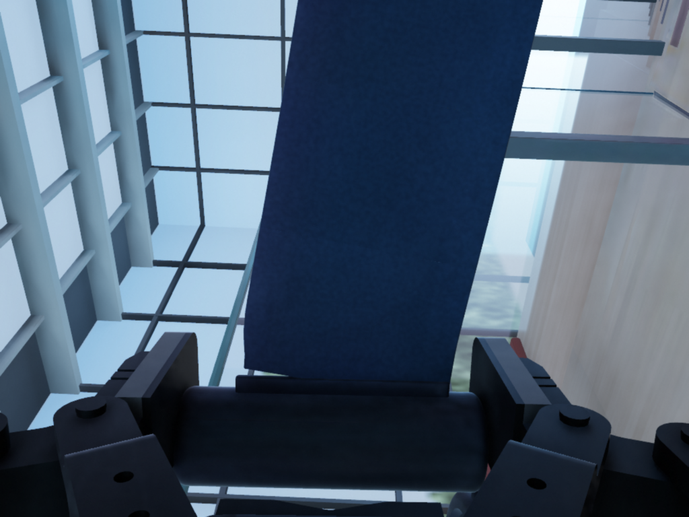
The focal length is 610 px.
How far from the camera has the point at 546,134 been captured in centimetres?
100.7

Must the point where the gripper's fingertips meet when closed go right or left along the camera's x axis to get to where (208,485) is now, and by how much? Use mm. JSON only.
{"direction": "left", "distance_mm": 27}

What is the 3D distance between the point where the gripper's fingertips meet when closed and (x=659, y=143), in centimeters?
100.6

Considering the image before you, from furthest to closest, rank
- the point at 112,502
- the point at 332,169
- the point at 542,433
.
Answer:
1. the point at 332,169
2. the point at 542,433
3. the point at 112,502

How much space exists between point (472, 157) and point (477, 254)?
21 millimetres

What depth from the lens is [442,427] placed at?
0.433ft

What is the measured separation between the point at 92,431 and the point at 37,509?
0.053ft

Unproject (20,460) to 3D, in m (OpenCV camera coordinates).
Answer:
(-0.053, 0.033, 0.100)

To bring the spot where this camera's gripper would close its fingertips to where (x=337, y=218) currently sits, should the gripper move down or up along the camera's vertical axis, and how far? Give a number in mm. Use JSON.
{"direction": "up", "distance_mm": 36}

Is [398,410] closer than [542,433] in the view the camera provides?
No

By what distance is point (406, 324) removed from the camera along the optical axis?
0.136 metres

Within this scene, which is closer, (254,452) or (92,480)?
(92,480)

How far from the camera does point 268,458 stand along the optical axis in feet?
0.426

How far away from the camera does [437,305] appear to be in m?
0.135

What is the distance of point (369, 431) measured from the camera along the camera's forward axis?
13.1 centimetres

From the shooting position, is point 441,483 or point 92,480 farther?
point 441,483

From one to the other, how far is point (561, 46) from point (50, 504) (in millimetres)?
2002

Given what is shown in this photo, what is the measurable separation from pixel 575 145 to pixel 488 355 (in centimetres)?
94.8

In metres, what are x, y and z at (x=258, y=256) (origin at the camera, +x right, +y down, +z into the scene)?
(-0.019, -0.001, 0.132)

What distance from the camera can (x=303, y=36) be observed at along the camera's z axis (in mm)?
121

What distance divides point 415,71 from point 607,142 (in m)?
0.971

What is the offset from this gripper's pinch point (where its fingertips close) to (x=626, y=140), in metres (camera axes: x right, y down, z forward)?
(0.461, -0.220, 0.846)

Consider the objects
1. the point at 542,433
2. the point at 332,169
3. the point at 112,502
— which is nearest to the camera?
the point at 112,502

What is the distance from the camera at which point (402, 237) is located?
0.432 feet

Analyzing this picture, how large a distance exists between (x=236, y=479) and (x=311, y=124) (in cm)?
7.7

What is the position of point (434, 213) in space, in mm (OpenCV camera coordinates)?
(19, -10, 131)

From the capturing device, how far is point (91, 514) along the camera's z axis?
0.236 feet
